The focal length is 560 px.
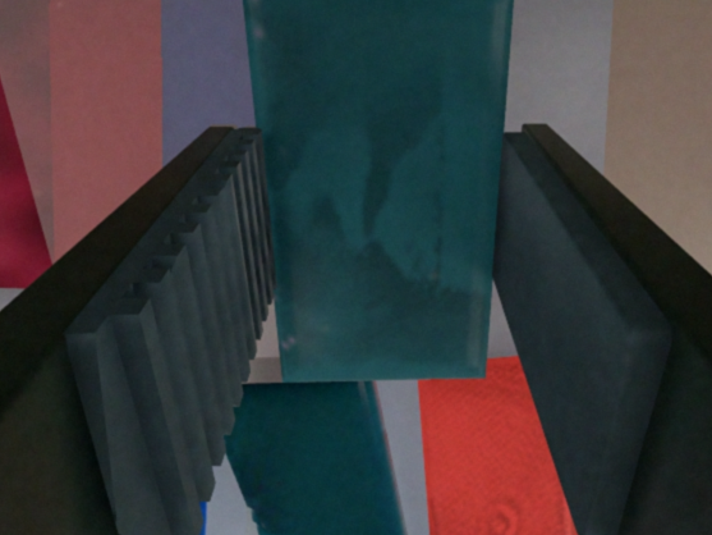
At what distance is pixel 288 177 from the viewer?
0.077 m

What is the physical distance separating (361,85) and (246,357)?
3.7 cm

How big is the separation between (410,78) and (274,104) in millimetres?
18

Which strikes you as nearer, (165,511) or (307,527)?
(165,511)

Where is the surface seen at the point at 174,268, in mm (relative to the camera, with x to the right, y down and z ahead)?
(-14, 0, 46)

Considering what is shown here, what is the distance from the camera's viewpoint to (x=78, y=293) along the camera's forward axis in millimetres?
41

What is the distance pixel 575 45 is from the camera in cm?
11.6

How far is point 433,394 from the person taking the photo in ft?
0.402

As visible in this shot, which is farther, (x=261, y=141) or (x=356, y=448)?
(x=356, y=448)

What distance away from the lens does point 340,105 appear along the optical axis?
7.2 cm

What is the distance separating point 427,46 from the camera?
6.8cm

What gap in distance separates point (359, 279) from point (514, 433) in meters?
0.062

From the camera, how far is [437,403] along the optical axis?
0.402ft

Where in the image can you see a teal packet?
(425, 131)

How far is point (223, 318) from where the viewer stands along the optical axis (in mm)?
59

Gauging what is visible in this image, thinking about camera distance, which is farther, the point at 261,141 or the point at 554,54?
the point at 554,54

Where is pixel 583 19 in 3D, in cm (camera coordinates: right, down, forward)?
(4.9, -5.4, 11.5)

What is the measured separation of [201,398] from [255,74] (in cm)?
4.2
